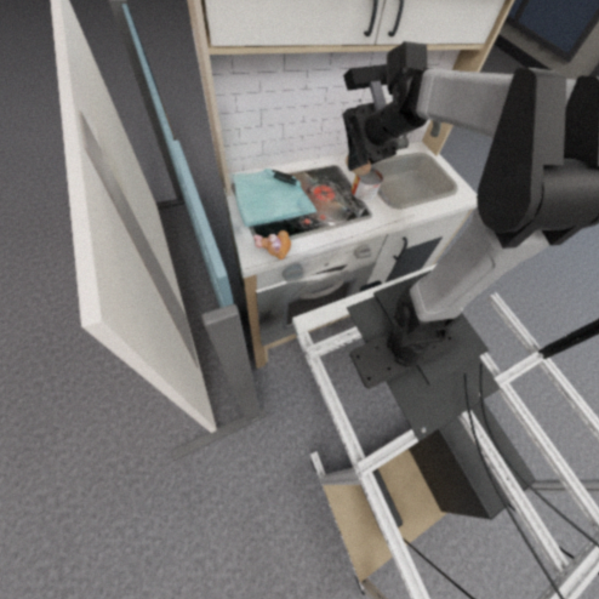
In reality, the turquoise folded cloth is 144 mm wide.
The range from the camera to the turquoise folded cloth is 714 mm.
